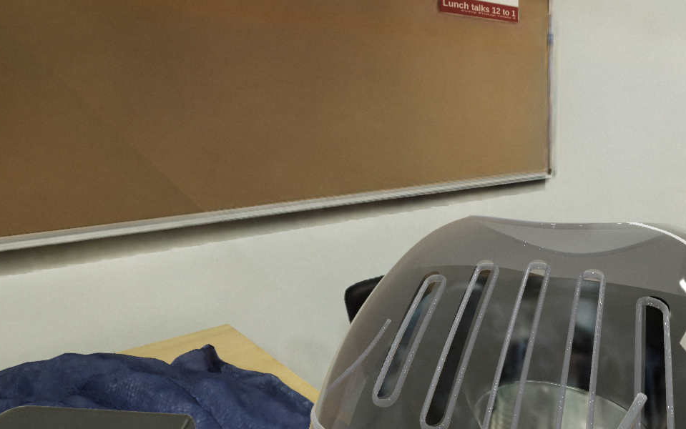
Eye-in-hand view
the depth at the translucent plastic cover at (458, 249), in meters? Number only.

0.150

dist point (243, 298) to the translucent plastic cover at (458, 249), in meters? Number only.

0.785

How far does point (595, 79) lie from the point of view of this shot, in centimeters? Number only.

147.2

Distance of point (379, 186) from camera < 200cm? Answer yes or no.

Yes.

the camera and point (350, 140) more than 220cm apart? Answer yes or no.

No.

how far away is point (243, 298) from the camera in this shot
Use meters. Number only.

0.891

